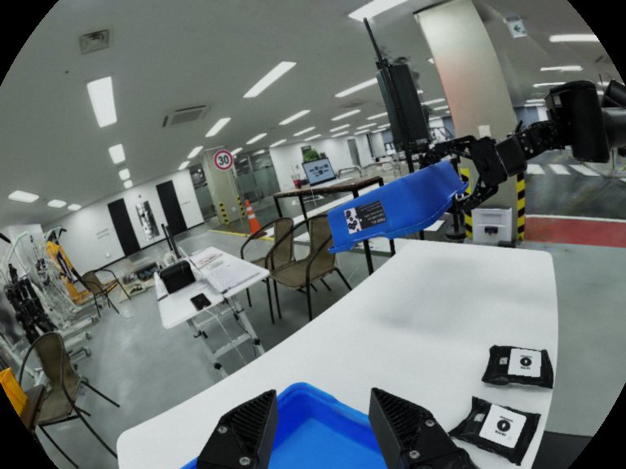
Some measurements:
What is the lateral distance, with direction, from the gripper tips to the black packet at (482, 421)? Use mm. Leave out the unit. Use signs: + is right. 228
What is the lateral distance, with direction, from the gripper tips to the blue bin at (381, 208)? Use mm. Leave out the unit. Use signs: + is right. 99
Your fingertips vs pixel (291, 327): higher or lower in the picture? lower
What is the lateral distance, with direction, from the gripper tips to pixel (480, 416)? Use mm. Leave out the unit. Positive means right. 230
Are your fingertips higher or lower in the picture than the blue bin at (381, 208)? lower
